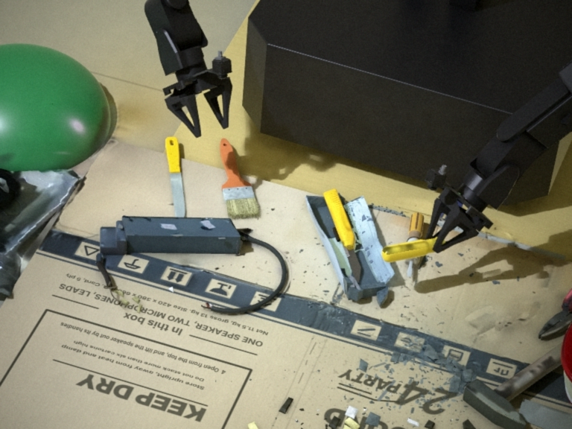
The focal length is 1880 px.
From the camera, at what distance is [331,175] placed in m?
3.505

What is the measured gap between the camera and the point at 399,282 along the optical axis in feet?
10.789

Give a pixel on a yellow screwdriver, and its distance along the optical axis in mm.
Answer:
(421, 247), 3206 mm

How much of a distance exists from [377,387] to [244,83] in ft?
2.401

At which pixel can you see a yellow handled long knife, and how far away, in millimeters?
(173, 162), 3470 millimeters

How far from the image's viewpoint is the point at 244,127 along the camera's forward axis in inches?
141.40

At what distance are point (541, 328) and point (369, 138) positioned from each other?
49.0 cm

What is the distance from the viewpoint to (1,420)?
9.813 ft

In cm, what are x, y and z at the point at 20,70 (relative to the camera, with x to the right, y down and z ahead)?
(-49.2, -26.7, 348.4)

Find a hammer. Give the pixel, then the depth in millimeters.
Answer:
[487, 396], 3055 millimeters

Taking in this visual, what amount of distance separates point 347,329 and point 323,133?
1.462 feet

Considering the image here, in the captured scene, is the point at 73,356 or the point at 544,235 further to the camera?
the point at 544,235

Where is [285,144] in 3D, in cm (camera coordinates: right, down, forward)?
(-0.1, -13.3, 356.4)

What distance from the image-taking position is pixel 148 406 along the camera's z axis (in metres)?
3.035

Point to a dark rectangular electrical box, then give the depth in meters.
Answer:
[172,233], 3.279 meters

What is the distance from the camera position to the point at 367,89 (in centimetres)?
337.2

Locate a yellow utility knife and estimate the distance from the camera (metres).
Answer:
[333, 196], 3.398 metres

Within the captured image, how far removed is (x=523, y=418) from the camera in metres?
3.069

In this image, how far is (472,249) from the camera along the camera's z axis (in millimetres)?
3364

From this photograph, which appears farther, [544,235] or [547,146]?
[544,235]

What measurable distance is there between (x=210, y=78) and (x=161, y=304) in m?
0.410
